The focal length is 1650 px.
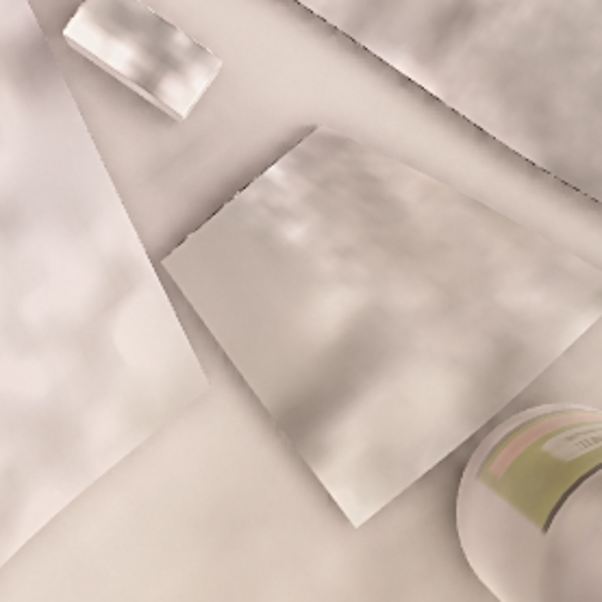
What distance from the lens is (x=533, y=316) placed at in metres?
0.53

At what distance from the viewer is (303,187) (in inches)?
20.05

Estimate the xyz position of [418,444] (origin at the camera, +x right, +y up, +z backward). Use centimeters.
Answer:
(3.7, -4.6, -52.9)

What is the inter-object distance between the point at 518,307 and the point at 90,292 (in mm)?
136

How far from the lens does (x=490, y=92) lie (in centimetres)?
52.1

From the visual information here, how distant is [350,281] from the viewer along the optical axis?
1.667 feet

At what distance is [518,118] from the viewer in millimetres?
521

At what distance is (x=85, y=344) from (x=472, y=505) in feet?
0.43

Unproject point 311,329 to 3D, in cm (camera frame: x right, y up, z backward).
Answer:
(0.3, -0.9, -51.1)

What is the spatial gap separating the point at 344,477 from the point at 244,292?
68mm

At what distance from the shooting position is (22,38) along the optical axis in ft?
1.70

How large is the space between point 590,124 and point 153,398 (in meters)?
0.16

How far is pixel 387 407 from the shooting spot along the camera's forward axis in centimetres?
52.2

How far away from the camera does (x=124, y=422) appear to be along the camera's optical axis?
1.728 ft
